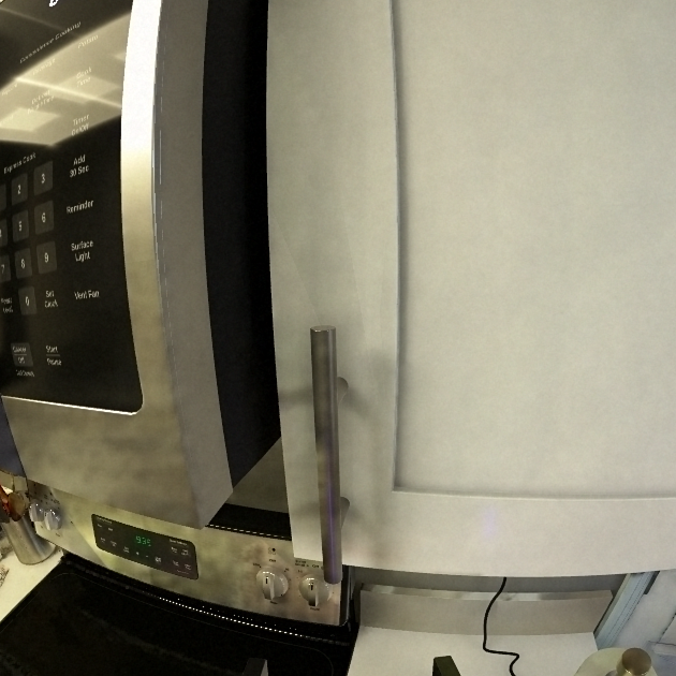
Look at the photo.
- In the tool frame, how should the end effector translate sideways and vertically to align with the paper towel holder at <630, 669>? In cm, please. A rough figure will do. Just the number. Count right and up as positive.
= [+27, -13]
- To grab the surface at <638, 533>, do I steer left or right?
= right
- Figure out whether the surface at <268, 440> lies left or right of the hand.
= left
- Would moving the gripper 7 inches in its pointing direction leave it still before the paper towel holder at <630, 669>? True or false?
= false
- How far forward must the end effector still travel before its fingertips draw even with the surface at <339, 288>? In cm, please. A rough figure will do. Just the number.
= 3
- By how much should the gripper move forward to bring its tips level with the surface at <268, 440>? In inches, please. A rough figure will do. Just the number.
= 4
